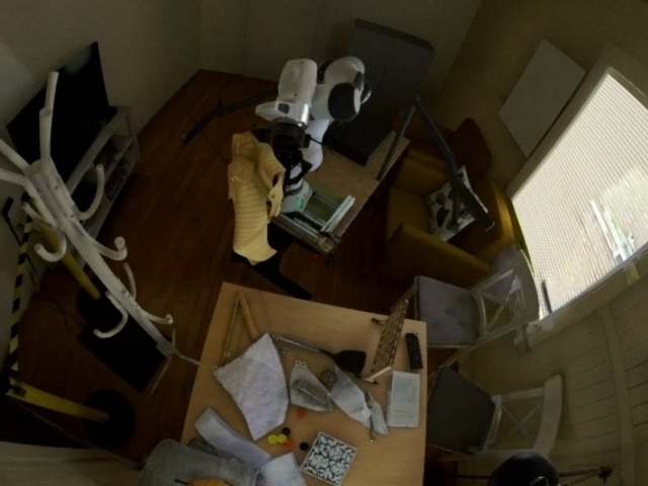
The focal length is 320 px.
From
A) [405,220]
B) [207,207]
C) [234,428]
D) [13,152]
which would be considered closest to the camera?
[13,152]

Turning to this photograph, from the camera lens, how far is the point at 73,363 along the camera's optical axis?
1.44 m

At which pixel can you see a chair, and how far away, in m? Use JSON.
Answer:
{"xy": [520, 269], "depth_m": 1.493}

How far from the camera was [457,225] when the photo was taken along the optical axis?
89.1 centimetres

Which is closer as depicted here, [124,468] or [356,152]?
[124,468]

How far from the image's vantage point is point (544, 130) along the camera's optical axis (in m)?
1.56

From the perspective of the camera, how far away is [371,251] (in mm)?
2446

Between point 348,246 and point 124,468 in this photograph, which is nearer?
point 124,468

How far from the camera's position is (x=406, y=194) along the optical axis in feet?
7.36

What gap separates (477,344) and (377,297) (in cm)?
81.8

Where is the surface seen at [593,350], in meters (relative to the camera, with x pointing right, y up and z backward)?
(1.198, -0.479, -0.979)

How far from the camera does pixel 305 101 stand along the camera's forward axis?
665mm

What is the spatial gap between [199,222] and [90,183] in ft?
3.00

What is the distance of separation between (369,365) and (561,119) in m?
1.74

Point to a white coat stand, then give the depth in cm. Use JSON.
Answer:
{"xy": [36, 179], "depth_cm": 36.7}

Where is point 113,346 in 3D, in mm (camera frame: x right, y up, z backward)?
(-1307, -646, -1586)

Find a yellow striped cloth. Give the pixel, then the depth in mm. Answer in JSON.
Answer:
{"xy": [251, 230], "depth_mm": 693}

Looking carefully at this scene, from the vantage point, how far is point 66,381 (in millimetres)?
1362

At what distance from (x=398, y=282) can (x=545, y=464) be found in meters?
1.84

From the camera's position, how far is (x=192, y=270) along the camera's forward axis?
2.02 m

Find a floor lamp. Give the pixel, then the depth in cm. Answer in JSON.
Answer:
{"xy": [517, 466], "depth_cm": 53.5}
